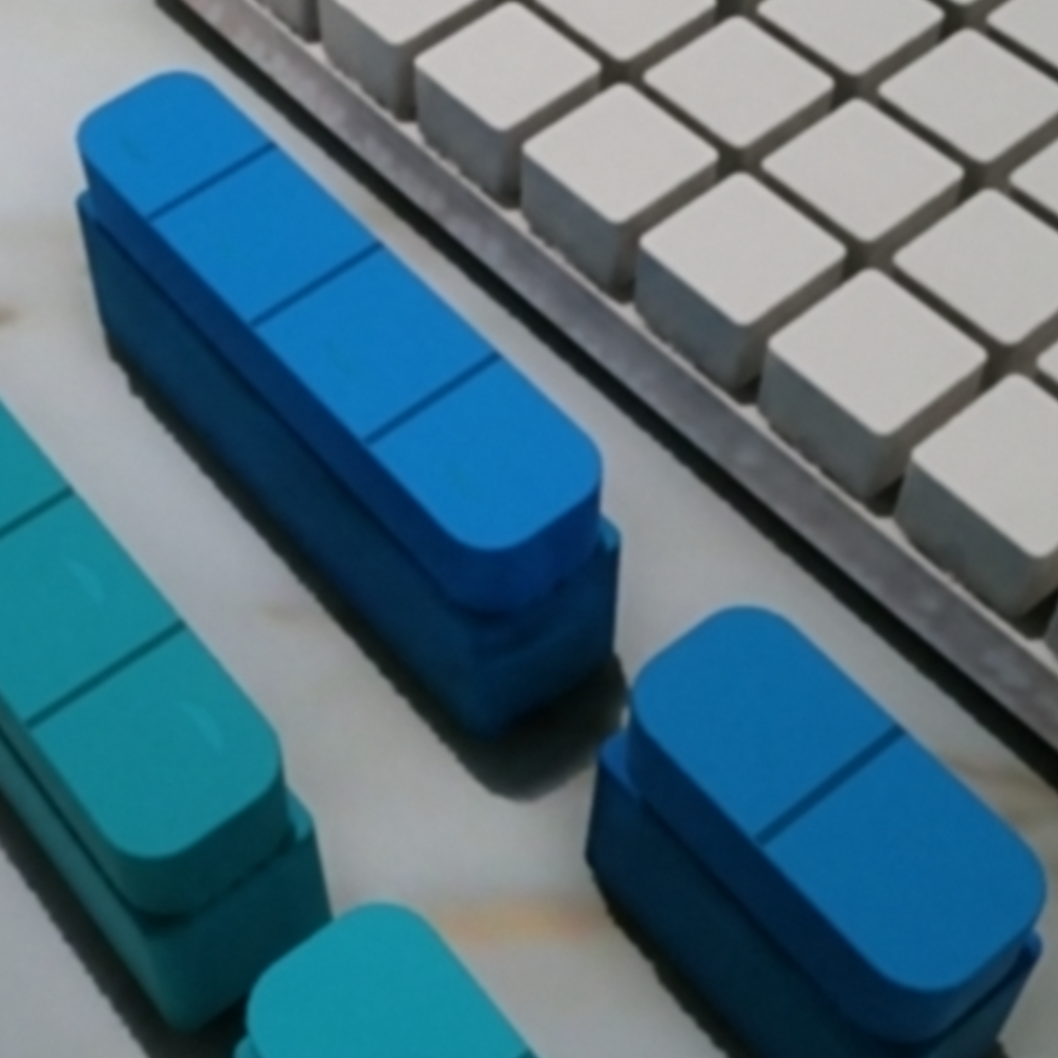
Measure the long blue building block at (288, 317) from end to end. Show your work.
Actual size ≈ 13.7 cm
Endpoints: (98, 106), (600, 664)
Size in pixels = √((600 − 98)² + (664 − 106)²) = 751 px
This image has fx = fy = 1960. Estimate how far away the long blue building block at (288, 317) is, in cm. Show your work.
Distance = focal length × actual size ÷ size in pixels = 1960 × 13.7 ÷ 751 = 35.8 cm
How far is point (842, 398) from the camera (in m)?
0.331
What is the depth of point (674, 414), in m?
0.373
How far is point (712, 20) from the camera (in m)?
0.400
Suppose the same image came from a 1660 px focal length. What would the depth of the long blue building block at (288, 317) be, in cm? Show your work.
Distance = focal length × actual size ÷ size in pixels = 1660 × 13.7 ÷ 751 = 30.3 cm
